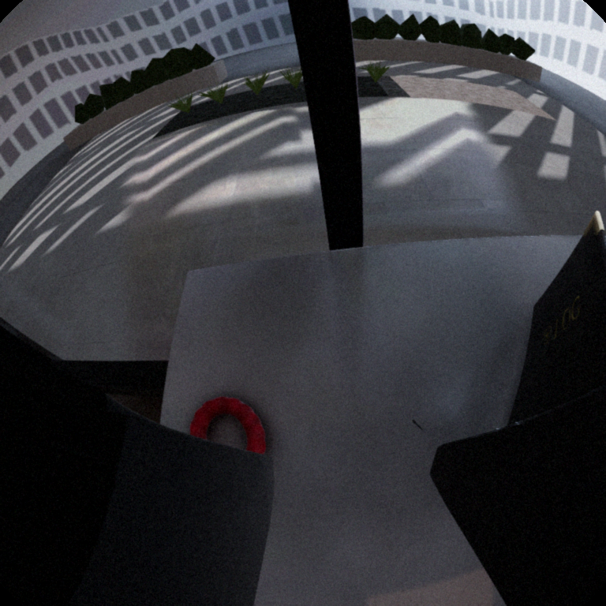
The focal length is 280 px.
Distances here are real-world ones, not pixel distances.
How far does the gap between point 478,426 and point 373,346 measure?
0.133 meters

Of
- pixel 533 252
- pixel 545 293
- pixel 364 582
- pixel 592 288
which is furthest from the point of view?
pixel 533 252

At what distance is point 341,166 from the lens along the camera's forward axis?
0.269 metres

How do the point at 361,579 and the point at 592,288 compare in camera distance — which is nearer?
the point at 592,288

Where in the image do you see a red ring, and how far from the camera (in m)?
(253, 444), 0.222 m

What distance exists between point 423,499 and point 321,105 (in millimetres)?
357

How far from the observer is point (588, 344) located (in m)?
0.111

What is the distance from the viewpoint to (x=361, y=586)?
0.151 meters

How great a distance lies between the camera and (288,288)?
330 mm

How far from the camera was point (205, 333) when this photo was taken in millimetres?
314

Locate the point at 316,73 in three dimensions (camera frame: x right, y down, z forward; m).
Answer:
(0.012, -0.194, 0.186)

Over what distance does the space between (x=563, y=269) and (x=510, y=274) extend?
0.112m

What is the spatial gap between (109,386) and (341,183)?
1057 mm

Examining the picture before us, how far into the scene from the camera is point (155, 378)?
84.2 centimetres

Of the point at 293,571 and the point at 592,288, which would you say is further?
the point at 293,571

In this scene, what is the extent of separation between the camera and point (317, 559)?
0.172 m

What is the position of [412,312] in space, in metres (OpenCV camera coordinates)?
(0.117, 0.010, 0.288)

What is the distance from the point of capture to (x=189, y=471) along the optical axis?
20 millimetres
